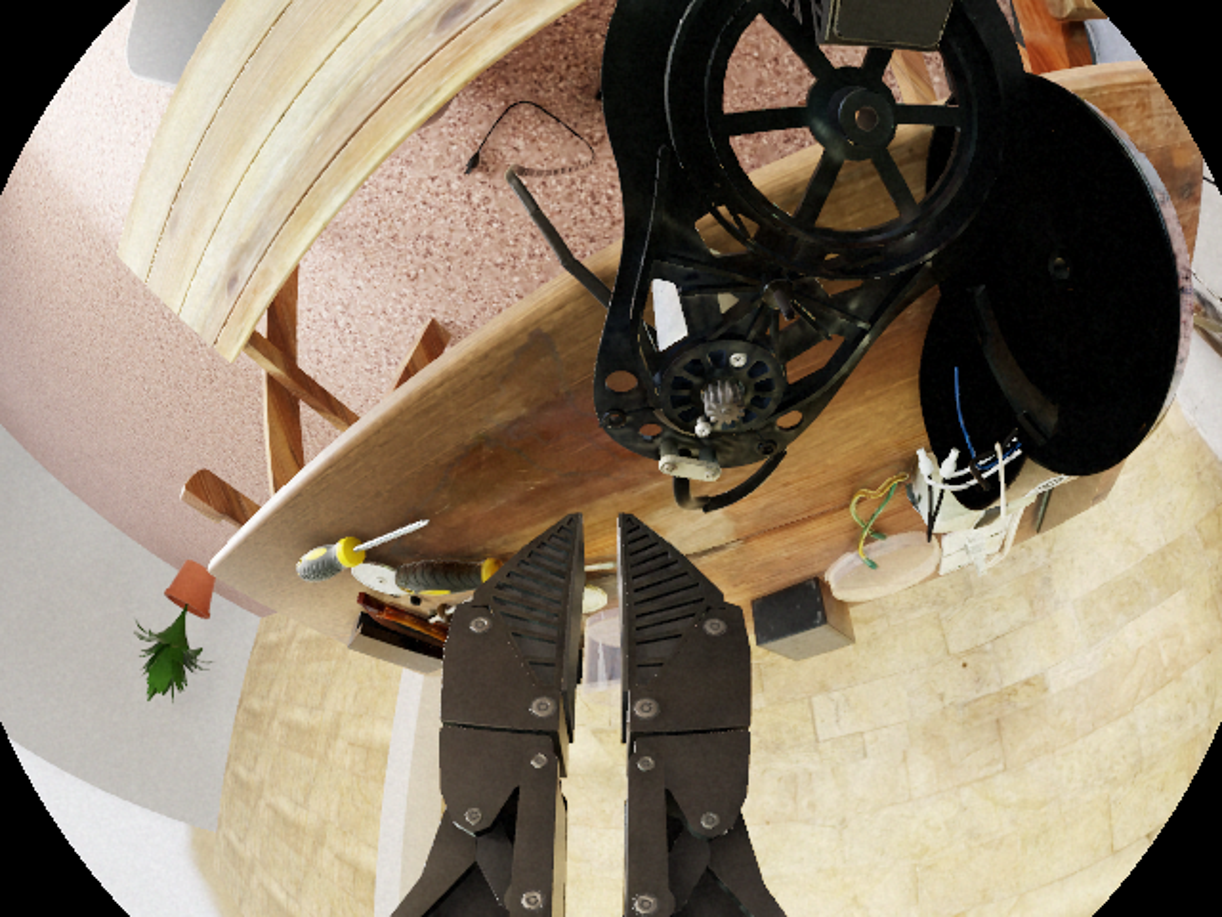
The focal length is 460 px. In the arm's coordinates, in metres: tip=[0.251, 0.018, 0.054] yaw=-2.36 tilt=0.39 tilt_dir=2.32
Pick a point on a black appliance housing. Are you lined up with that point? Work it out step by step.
Black appliance housing: at (1041, 354)
Going straight down, the gripper lands at: (607, 358)
Gap right in the image ≈ 0.172 m
Gap up in the image ≈ 0.066 m
Image right, in the arm's axes = (cos(yaw), sin(yaw)) = (cos(-2.36), sin(-2.36)) = (-0.710, -0.704)
Image up, in the arm's axes = (-sin(yaw), cos(yaw)) = (0.704, -0.710)
Move = gap right · image right + gap up · image up = 0.172 · (-0.710, -0.704) + 0.066 · (0.704, -0.710) = (-0.076, -0.168) m
Goal = tip + move = (0.251, 0.018) + (-0.076, -0.168) = (0.175, -0.150) m
Length of the move = √((-0.076)² + (-0.168)²) = 0.184 m
Lined up (within 0.02 m)? 0.184 ≥ 0.02, so no
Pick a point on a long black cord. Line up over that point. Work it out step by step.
Long black cord: at (543, 224)
Going straight down, the gripper lands at: (607, 358)
Gap right in the image ≈ -0.029 m
Gap up in the image ≈ 0.057 m
Image right, in the arm's axes = (cos(yaw), sin(yaw)) = (cos(-2.36), sin(-2.36)) = (-0.710, -0.704)
Image up, in the arm's axes = (-sin(yaw), cos(yaw)) = (0.704, -0.710)
Move = gap right · image right + gap up · image up = -0.029 · (-0.710, -0.704) + 0.057 · (0.704, -0.710) = (0.061, -0.020) m
Goal = tip + move = (0.251, 0.018) + (0.061, -0.020) = (0.312, -0.002) m
Length of the move = √(0.061² + (-0.020)²) = 0.064 m
Lined up before moving (within 0.02 m)? 0.064 ≥ 0.02, so no
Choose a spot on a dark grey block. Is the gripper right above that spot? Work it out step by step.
Dark grey block: at (823, 627)
Going straight down, the gripper lands at: (607, 358)
Gap right in the image ≈ 0.195 m
Gap up in the image ≈ -0.244 m
Image right, in the arm's axes = (cos(yaw), sin(yaw)) = (cos(-2.36), sin(-2.36)) = (-0.710, -0.704)
Image up, in the arm's axes = (-sin(yaw), cos(yaw)) = (0.704, -0.710)
Move = gap right · image right + gap up · image up = 0.195 · (-0.710, -0.704) + (-0.244) · (0.704, -0.710) = (-0.310, 0.036) m
Goal = tip + move = (0.251, 0.018) + (-0.310, 0.036) = (-0.059, 0.054) m
Length of the move = √((-0.310)² + 0.036²) = 0.312 m
Lined up (within 0.02 m)? 0.312 ≥ 0.02, so no
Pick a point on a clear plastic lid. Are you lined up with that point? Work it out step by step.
Clear plastic lid: at (850, 577)
Going straight down, the gripper lands at: (607, 358)
Gap right in the image ≈ 0.210 m
Gap up in the image ≈ -0.203 m
Image right, in the arm's axes = (cos(yaw), sin(yaw)) = (cos(-2.36), sin(-2.36)) = (-0.710, -0.704)
Image up, in the arm's axes = (-sin(yaw), cos(yaw)) = (0.704, -0.710)
Move = gap right · image right + gap up · image up = 0.210 · (-0.710, -0.704) + (-0.203) · (0.704, -0.710) = (-0.292, -0.004) m
Goal = tip + move = (0.251, 0.018) + (-0.292, -0.004) = (-0.041, 0.014) m
Length of the move = √((-0.292)² + (-0.004)²) = 0.292 m
Lined up (within 0.02 m)? 0.292 ≥ 0.02, so no
